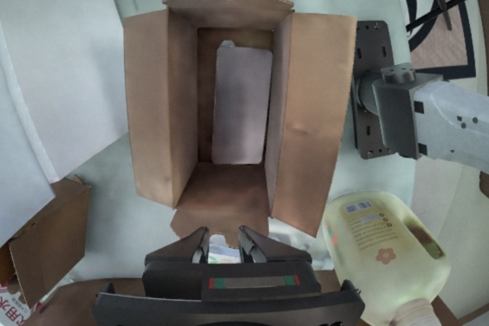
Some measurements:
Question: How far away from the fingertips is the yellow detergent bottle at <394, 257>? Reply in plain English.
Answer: The yellow detergent bottle at <394, 257> is 8.4 inches away.

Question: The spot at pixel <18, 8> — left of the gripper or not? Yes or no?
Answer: yes

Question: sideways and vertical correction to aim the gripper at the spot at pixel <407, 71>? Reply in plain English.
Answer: 6.8 inches to the right and 5.4 inches up, then it's aligned.

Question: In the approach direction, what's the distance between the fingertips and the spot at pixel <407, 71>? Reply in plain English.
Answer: The spot at pixel <407, 71> is 1.7 inches ahead.

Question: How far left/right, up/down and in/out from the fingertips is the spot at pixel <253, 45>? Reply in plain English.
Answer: It needs 1.7 inches to the right, 6.6 inches up and 7.7 inches forward.

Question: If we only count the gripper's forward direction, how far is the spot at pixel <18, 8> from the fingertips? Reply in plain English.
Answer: About 1.1 inches, forward only.

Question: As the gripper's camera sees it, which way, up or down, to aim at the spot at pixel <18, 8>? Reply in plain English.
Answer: Go up.

